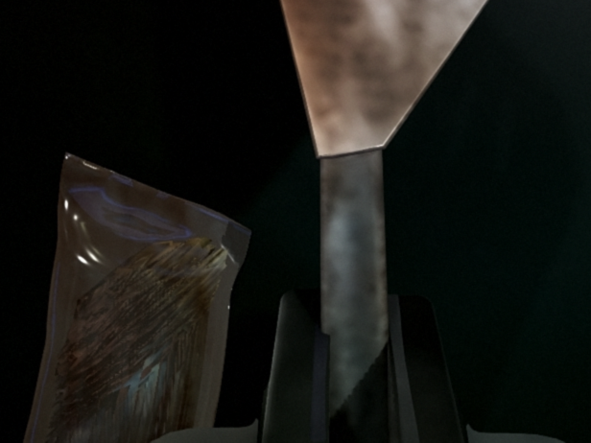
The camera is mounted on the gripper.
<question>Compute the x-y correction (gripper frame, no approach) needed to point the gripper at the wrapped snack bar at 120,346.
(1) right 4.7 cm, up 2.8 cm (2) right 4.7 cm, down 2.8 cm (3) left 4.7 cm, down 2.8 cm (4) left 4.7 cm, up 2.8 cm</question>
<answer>3</answer>
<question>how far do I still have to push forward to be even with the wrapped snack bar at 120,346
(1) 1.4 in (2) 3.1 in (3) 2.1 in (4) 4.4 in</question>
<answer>3</answer>
